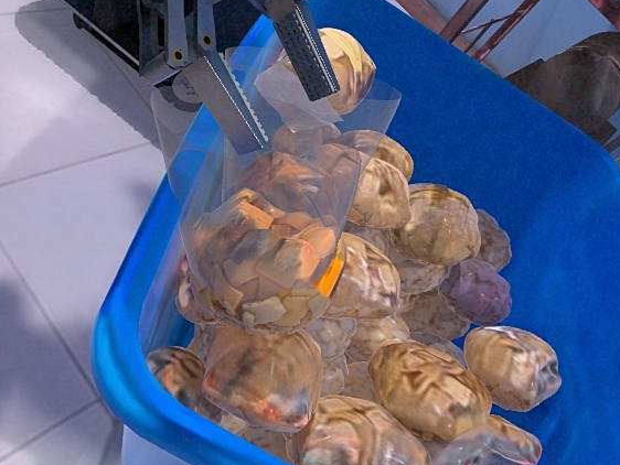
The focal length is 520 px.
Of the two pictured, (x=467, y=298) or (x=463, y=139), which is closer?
(x=467, y=298)

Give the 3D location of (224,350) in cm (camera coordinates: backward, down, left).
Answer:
(-46.3, 10.8, 7.8)

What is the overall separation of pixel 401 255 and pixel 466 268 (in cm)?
11.3

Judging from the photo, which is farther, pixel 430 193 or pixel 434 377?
pixel 430 193

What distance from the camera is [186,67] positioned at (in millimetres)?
282

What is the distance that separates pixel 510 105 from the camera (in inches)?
32.66

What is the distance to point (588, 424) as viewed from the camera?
607 mm

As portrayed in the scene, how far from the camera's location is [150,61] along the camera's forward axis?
0.872 feet

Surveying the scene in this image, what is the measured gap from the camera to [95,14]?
971mm

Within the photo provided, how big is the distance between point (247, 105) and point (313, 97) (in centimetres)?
7.2

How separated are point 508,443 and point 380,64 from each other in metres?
0.566

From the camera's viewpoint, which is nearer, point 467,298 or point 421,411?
point 421,411

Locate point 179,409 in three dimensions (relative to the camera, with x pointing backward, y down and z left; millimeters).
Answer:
(-290, 102, 76)

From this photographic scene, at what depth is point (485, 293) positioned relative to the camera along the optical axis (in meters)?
0.749

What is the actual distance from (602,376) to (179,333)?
592mm

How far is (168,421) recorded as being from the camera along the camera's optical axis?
0.927 feet

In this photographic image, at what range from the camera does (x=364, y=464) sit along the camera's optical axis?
499 millimetres

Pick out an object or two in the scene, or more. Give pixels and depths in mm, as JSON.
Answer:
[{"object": "snack bag", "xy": [288, 369], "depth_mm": 447}]
